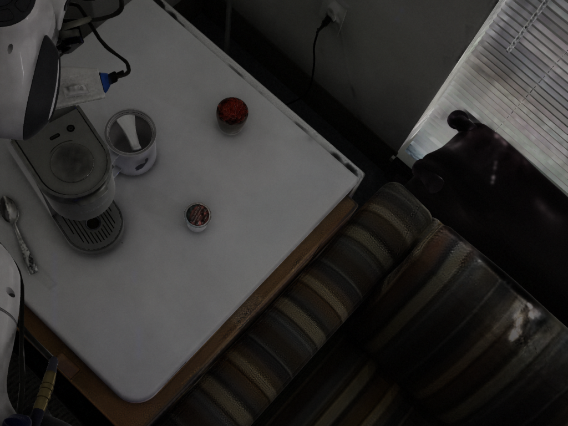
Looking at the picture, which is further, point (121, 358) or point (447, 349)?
point (447, 349)

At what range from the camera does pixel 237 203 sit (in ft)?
4.777

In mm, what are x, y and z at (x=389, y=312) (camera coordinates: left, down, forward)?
(-204, 193, 1485)

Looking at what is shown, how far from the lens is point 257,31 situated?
2208mm

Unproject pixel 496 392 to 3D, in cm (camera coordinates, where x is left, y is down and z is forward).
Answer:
(-39.4, 33.3, 141.9)

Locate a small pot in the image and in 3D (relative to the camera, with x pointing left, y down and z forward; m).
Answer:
[232,107], at (0.099, -0.200, 1.453)

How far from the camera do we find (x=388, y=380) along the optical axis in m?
1.623

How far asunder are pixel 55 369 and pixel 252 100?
956 mm

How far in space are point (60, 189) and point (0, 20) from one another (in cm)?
41.6

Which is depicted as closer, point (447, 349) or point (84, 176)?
point (84, 176)

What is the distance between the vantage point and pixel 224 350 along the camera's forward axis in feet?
4.864

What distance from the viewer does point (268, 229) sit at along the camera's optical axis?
4.745 ft

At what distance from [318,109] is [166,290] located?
1.050m

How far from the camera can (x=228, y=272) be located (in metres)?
1.410

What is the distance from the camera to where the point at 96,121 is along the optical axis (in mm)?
1476

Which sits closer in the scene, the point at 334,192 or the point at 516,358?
the point at 516,358

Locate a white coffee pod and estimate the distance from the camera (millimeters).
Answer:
(199, 218), 1389 millimeters

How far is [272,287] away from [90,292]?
33.4 cm

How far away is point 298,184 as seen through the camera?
148.4 centimetres

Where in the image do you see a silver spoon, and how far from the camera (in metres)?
(8, 206), 1.398 metres
